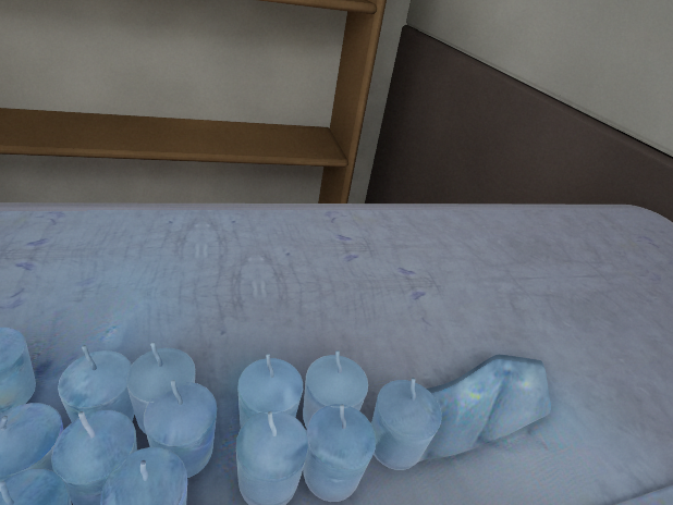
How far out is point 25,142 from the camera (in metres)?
1.177

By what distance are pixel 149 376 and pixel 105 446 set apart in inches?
1.65

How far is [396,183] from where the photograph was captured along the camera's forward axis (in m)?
1.537

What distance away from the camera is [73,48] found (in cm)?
128.9

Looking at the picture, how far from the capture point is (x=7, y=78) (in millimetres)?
1296

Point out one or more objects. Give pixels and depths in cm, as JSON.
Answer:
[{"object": "blue candle", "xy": [87, 476], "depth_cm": 21.6}]

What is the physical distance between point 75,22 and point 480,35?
1143mm

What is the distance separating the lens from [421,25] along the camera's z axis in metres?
1.350

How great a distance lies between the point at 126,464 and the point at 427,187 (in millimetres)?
1199

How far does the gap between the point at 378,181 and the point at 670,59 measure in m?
1.111

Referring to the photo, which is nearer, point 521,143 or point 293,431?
point 293,431

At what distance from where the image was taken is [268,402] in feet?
0.851

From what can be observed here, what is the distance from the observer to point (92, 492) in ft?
0.723

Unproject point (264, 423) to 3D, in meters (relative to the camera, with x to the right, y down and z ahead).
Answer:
(-0.039, 0.090, 0.248)

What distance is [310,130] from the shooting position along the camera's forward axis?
1.574 meters

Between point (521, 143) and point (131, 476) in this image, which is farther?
point (521, 143)

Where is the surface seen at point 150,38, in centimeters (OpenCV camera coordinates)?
(-57.6, -66.3, 132.2)
